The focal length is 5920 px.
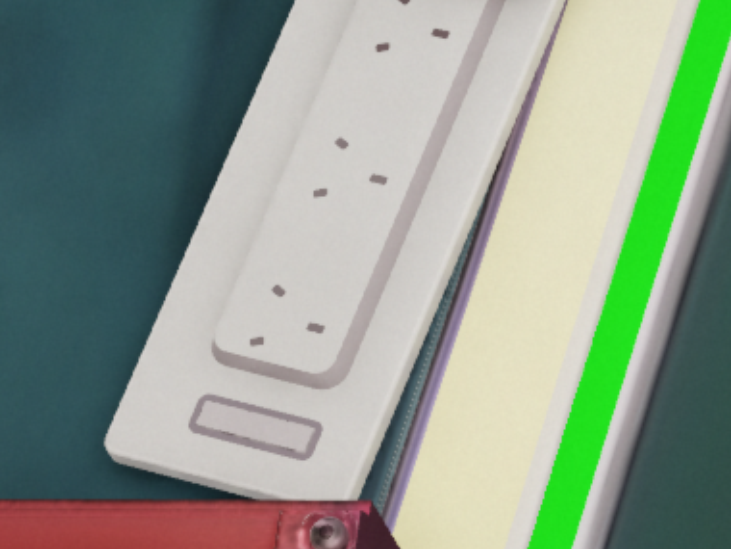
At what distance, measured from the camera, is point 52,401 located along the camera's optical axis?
1229 millimetres

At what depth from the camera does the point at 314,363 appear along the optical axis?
1.207 metres

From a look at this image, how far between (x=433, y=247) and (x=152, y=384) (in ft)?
0.211

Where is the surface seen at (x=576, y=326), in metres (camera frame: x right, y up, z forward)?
(0.043, -0.011, 1.205)

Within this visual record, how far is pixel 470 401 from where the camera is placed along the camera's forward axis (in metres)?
1.203

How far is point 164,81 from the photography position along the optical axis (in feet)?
4.131

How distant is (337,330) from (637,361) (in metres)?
0.062

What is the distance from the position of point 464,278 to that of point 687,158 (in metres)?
0.052

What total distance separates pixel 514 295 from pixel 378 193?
1.43 inches

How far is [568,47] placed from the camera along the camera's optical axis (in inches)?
48.69

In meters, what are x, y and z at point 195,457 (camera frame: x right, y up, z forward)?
(-0.035, -0.037, 1.208)

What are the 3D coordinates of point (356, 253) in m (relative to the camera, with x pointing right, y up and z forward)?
(-0.002, 0.004, 1.217)

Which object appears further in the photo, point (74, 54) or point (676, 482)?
point (74, 54)

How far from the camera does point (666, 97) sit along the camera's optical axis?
4.021ft

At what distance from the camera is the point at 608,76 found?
1.231m

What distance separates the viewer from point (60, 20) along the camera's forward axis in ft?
4.178

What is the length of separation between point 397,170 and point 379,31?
0.112ft

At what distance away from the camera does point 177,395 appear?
1.215 m

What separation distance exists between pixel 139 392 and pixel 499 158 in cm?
8.9
